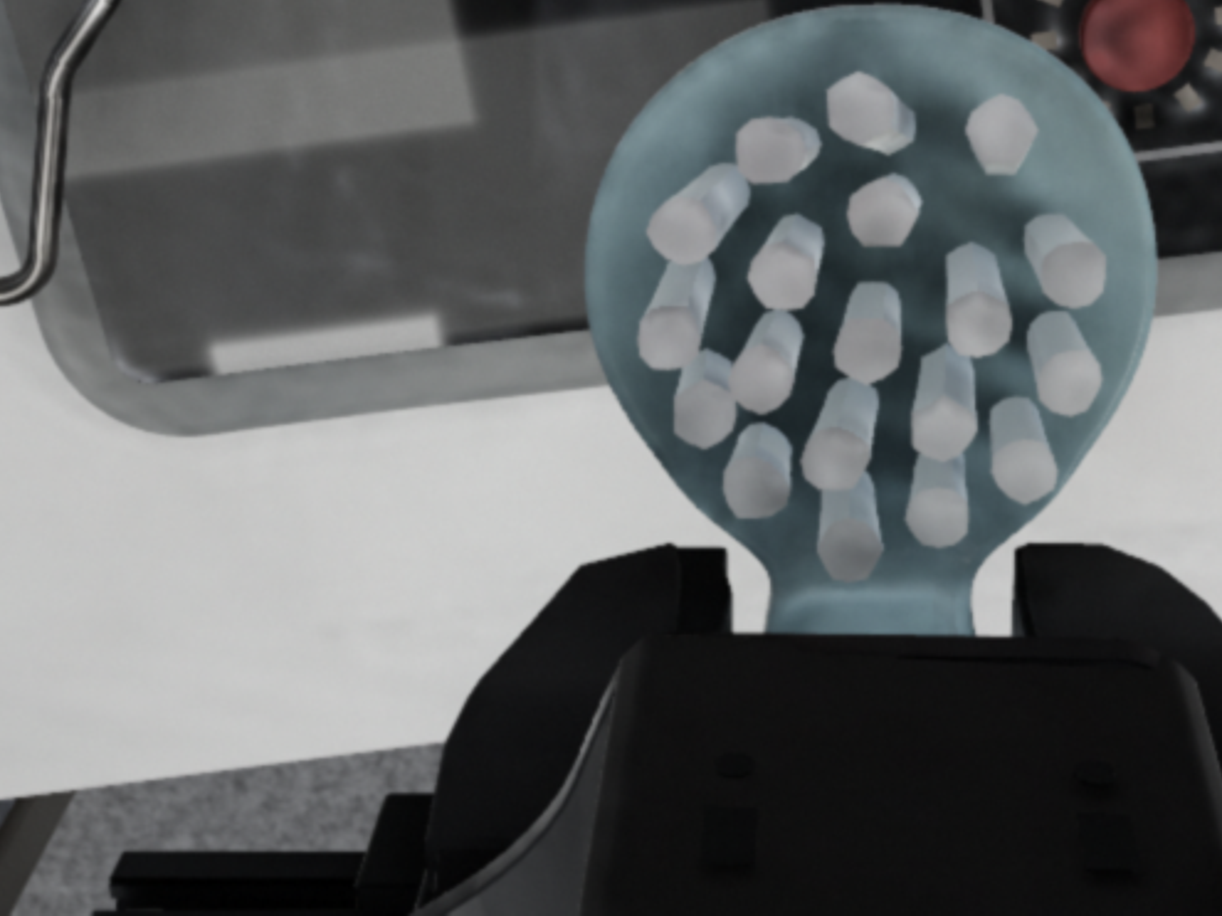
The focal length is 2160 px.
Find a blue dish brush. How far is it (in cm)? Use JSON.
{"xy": [978, 287], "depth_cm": 14.2}
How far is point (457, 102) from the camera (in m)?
0.23
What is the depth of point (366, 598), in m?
0.26
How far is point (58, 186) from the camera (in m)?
0.20
